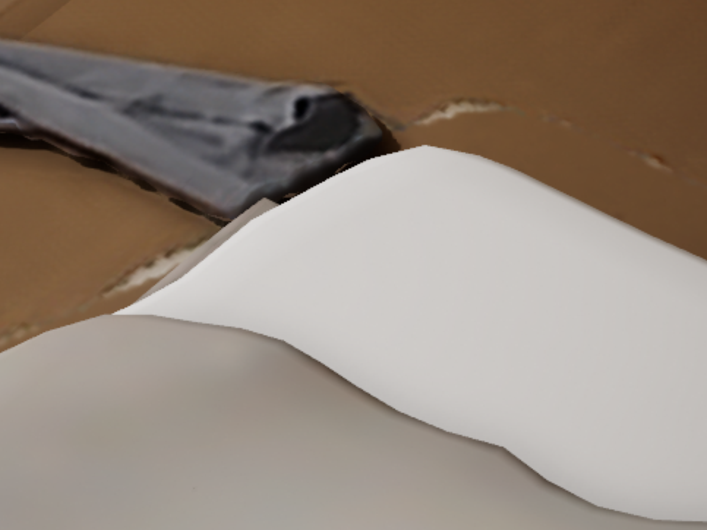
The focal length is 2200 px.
Is it the grey fabric strip located at (154, 120) or point (565, 233) that's farther from the camera?
=> the grey fabric strip located at (154, 120)
Tell which is farther away: point (488, 280) or point (453, 82).
=> point (453, 82)
how far away is point (261, 173) from point (142, 413)
Answer in cm. No need to be exact. Say it as you would aloud.
=> seventeen centimetres
distance camera point (261, 173)
Answer in cm. No need to be exact. Say it as you would aloud.
=> sixty-five centimetres
depth from camera for point (242, 161)
Answer in cm. No need to be exact. Say it as you would aloud.
=> sixty-five centimetres
Now find how far point (659, 81) is from the grey fabric strip located at (154, 120). Answer in cm. No need to be exact. Say it as you would aloud.
=> sixteen centimetres
